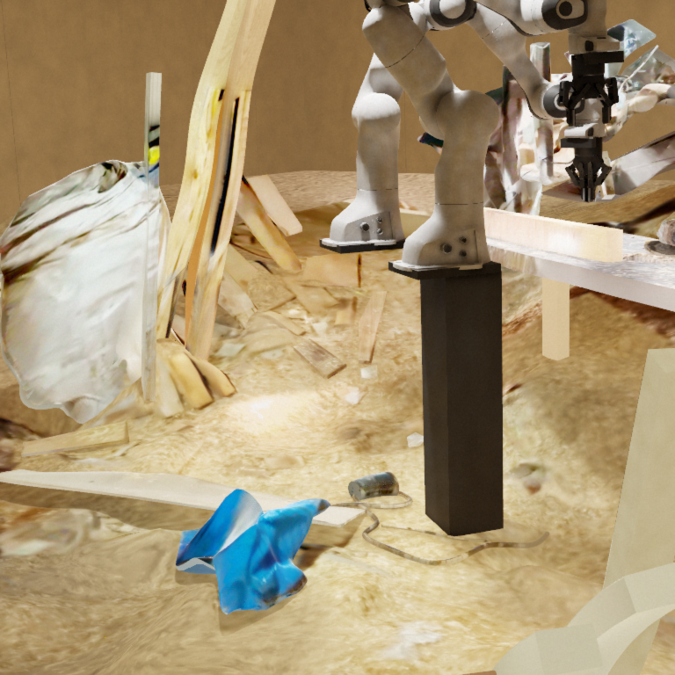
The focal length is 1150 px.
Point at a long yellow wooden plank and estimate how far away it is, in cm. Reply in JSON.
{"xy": [548, 231], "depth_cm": 285.9}
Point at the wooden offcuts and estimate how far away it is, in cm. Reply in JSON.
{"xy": [266, 202], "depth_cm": 415.8}
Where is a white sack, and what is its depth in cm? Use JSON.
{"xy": [85, 219], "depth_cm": 316.1}
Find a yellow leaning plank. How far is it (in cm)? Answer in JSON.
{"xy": [190, 194], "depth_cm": 322.6}
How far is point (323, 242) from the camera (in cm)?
306.4
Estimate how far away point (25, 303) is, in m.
3.214
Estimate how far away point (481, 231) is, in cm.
258.1
